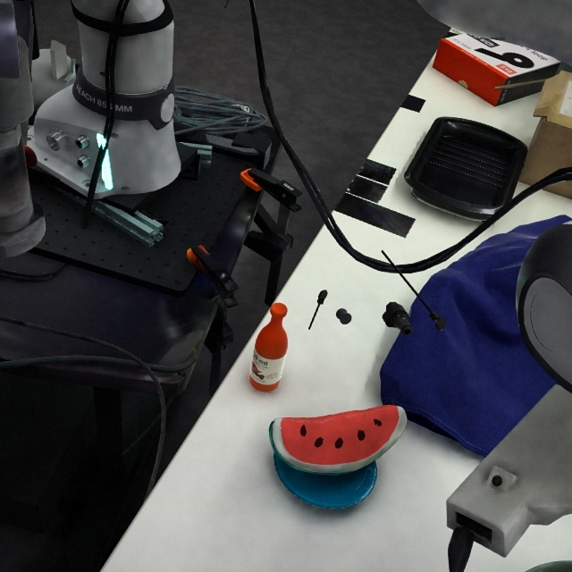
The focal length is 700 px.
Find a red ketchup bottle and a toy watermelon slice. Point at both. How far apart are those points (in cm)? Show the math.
Red ketchup bottle: at (273, 336), depth ~ 67.6 cm
Toy watermelon slice: at (357, 438), depth ~ 63.8 cm
Gap across the image ~ 11.9 cm
Depth gap = 67.6 - 63.8 = 3.8 cm
Straight-line distance = sqrt(gap across the image**2 + depth gap**2) = sqrt(11.9**2 + 3.8**2) = 12.5 cm
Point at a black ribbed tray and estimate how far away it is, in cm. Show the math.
Pixel: (464, 160)
Opposite edges: (417, 150), (516, 185)
Apparent size = sqrt((516 - 417)**2 + (185 - 150)**2) = 105 px
True size ~ 15.3 cm
Distance = focal length * true size / apparent size = 700 * 15.3 / 105 = 102.0 cm
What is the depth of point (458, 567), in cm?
36.0
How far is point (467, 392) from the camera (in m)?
0.72
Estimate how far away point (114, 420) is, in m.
1.26
